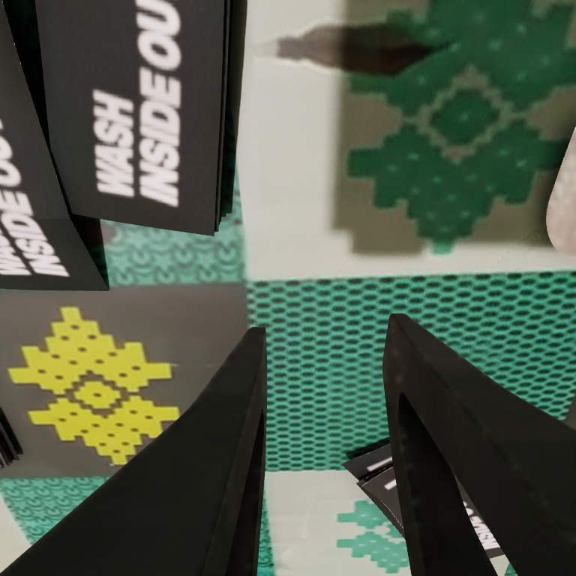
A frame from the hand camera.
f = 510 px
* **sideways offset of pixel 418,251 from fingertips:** 3.1 centimeters right
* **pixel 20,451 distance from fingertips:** 16.4 centimeters
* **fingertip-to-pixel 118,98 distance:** 7.3 centimeters
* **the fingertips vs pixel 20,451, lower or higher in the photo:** higher
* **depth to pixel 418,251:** 15.2 centimeters
